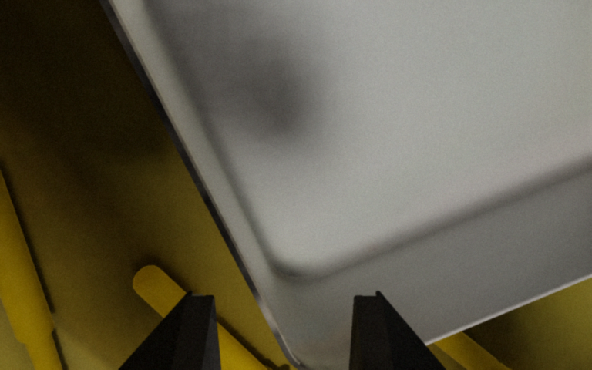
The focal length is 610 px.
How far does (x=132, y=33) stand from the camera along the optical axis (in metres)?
0.13

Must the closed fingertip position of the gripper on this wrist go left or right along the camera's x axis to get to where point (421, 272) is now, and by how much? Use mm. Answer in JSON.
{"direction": "right", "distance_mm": 50}

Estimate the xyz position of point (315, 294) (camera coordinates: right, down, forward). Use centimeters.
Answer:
(0.8, 4.2, 23.4)

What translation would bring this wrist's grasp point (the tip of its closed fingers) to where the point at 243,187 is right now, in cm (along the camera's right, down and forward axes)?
(-1.6, -3.5, 6.9)

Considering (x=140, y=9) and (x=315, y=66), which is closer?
(x=140, y=9)

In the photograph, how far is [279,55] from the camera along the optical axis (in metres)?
0.19

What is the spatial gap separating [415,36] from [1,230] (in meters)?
0.14

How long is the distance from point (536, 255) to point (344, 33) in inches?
4.25

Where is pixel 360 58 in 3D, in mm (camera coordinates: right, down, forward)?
(21, -41, 196)

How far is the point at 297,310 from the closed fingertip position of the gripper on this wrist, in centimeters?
8.2

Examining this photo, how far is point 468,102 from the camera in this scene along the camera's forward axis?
0.709 feet

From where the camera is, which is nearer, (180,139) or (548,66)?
(180,139)

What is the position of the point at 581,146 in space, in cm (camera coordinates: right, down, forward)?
(11.3, -1.5, 24.1)

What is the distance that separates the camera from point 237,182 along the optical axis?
210mm

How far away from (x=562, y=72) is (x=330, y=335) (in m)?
0.13

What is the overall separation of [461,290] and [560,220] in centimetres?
4.9

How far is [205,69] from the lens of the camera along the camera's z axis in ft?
0.61

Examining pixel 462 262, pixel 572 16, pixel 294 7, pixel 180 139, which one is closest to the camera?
pixel 180 139

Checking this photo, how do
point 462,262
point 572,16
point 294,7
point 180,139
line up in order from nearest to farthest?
point 180,139
point 294,7
point 572,16
point 462,262

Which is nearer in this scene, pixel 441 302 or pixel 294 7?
pixel 294 7

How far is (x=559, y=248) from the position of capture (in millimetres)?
222

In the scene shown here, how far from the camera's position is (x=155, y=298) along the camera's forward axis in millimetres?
215

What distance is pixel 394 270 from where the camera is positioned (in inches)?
9.20

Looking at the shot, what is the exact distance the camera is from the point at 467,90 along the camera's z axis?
213 mm

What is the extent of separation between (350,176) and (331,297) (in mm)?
48

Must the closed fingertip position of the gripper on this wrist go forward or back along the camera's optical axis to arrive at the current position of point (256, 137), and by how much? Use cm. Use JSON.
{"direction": "forward", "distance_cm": 5.9}

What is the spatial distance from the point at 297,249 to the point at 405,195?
46 mm
